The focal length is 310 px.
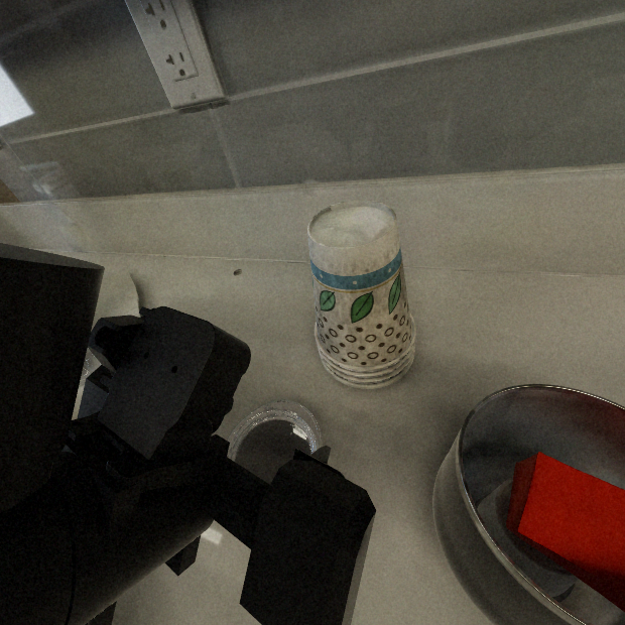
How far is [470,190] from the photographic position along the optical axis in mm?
300

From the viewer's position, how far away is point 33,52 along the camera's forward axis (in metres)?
0.314

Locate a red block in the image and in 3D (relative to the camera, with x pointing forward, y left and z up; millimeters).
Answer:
(619,552), at (133, -109, -84)

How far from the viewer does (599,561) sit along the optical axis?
5.30 inches

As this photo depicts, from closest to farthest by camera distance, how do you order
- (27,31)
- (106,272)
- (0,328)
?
(0,328), (27,31), (106,272)

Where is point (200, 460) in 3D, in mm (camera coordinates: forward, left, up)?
(133, 48, -60)

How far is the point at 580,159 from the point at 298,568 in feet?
1.143

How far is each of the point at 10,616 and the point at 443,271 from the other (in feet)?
1.271

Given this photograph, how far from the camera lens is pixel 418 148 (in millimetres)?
294

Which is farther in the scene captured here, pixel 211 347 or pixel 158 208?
pixel 158 208

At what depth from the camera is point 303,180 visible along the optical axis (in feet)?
1.150

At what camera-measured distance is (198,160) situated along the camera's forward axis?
36.7cm

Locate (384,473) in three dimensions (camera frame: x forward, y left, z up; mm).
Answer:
(246, -50, -114)

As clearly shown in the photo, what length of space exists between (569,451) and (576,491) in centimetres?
4.9

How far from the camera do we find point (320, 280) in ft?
0.743

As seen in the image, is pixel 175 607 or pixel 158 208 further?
pixel 158 208

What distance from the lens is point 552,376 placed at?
273 millimetres

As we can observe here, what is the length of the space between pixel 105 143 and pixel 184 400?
441mm
